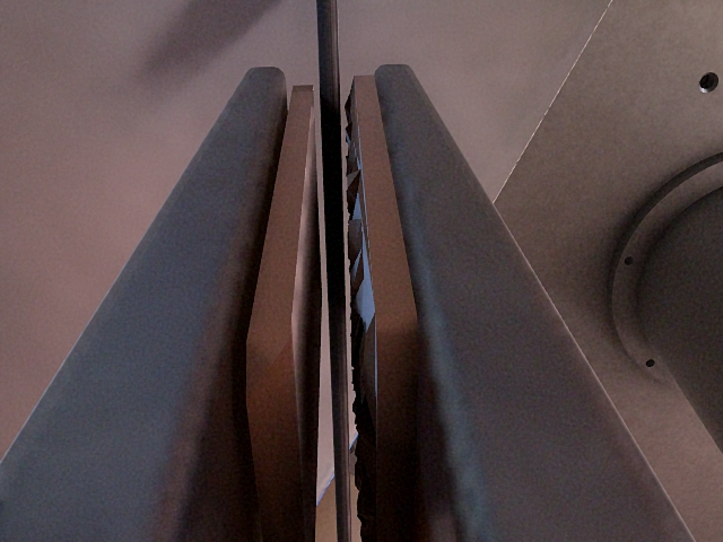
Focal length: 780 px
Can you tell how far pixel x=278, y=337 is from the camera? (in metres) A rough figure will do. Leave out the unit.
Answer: 0.04
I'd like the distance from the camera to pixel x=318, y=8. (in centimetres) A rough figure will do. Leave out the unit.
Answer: 7
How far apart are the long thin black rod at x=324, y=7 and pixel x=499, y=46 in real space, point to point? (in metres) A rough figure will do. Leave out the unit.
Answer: 0.06
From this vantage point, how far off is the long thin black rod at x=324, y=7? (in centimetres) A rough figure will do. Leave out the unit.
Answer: 7
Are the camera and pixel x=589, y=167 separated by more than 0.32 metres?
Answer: yes
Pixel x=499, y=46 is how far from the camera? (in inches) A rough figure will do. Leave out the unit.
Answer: 5
